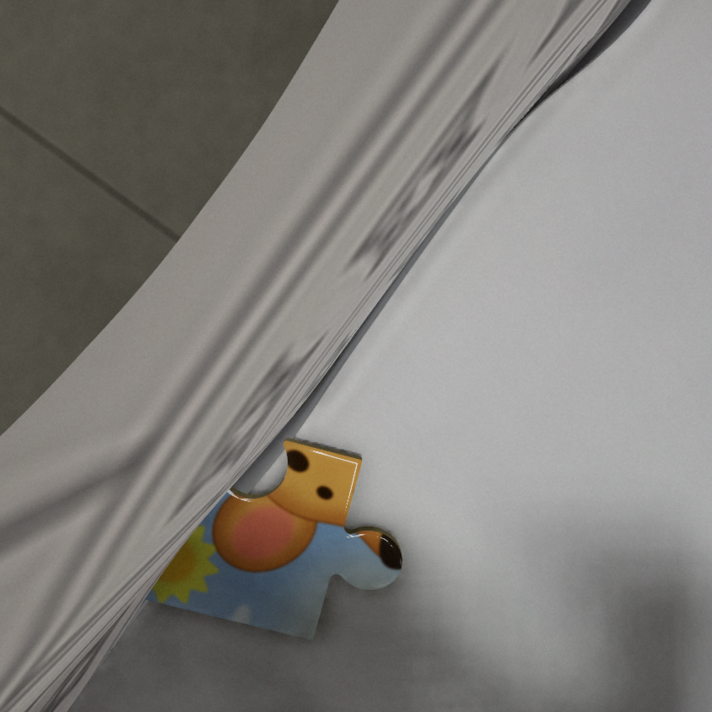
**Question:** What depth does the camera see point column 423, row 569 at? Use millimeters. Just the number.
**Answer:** 125

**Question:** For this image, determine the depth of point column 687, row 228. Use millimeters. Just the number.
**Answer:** 116

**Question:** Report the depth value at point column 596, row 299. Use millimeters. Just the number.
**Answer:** 118

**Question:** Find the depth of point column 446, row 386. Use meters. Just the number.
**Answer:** 0.121

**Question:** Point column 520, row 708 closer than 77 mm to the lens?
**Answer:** No.

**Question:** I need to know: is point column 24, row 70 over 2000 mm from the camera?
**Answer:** No.

